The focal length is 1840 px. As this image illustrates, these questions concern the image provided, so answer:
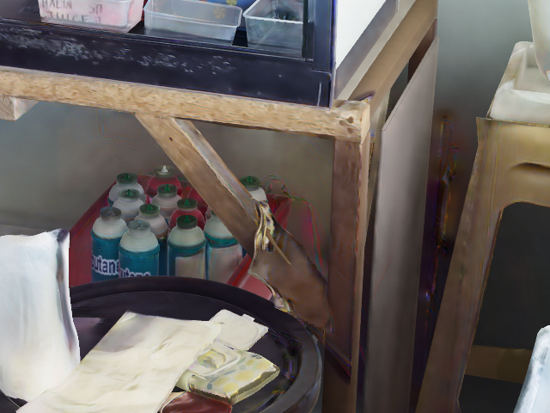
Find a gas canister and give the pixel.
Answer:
(185, 238)

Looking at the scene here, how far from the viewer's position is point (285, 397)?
2472 millimetres

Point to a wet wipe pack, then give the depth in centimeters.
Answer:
(218, 368), 248.2 centimeters

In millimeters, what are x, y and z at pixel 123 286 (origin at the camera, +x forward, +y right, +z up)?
(2760, -227, -121)

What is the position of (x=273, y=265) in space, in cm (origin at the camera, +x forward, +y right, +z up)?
(262.8, -0.2, -8.4)

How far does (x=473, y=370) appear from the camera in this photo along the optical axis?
321.7 centimetres

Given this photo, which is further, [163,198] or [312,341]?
[163,198]

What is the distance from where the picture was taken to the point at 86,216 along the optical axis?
3.069m

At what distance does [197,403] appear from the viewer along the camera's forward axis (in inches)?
96.03

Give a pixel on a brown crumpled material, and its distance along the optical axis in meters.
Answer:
[304, 280], 2.639 meters

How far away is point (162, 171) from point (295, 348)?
0.635 meters

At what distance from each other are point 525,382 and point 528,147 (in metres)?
1.124

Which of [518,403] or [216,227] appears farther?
[216,227]

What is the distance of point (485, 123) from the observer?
2747mm

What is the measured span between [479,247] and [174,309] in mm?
480

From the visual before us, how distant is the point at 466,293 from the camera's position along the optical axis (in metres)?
2.844

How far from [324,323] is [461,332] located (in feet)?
1.054

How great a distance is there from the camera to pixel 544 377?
1667 millimetres

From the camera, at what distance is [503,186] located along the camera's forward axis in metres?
2.772

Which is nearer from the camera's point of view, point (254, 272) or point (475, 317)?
point (254, 272)
